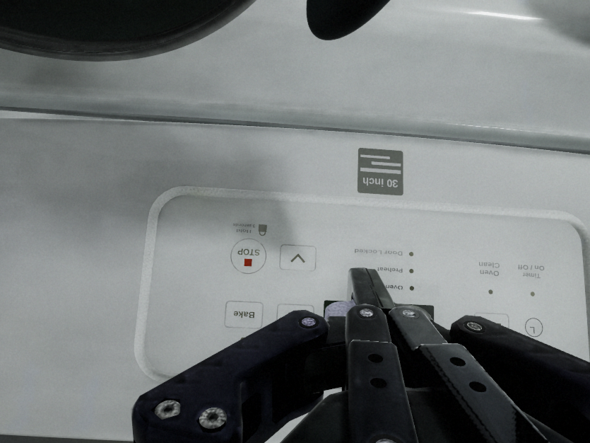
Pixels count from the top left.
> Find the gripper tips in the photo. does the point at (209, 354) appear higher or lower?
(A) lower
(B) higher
A
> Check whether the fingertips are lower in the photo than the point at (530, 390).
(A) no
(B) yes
A
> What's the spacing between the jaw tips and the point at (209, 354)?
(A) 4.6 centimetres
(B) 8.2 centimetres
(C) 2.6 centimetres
B
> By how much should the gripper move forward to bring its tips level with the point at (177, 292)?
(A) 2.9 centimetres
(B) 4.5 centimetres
A
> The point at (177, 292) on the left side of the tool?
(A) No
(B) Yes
B
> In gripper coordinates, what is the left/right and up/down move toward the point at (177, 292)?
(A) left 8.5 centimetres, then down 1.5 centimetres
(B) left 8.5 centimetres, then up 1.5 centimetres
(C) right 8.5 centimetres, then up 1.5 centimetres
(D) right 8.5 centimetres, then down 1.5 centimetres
A
